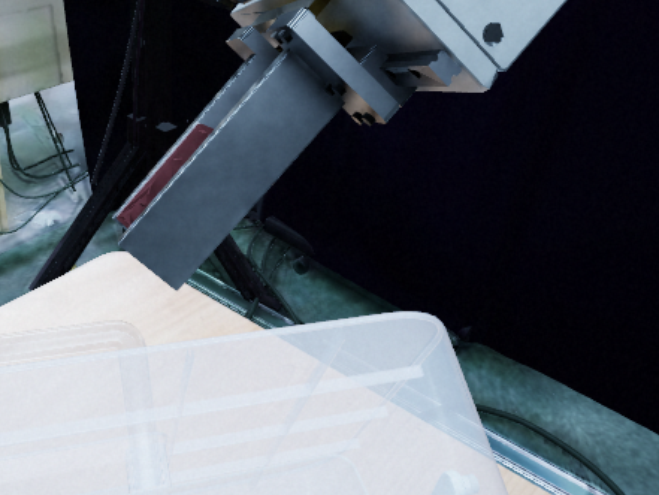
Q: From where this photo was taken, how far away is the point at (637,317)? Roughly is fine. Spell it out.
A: One hundred forty-five centimetres
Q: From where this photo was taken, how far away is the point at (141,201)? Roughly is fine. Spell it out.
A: Twenty-five centimetres
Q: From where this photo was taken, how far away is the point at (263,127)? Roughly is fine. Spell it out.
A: Twenty-two centimetres
